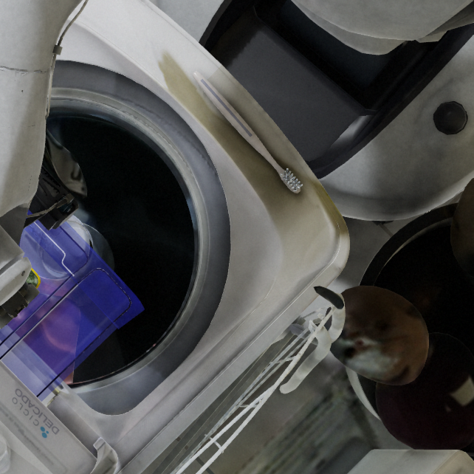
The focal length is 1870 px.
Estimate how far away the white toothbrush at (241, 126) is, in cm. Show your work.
Actual span ~ 18.5 cm
Endpoints: (193, 72), (299, 191)
Span in the image = sqrt((299 - 193)**2 + (191 - 72)**2) = 159 px
Depth = focal length * actual span / span in the image = 1870 * 18.5 / 159 = 217.6 cm
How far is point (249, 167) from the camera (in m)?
2.17
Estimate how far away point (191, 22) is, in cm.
271.9
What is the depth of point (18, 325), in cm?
211.7
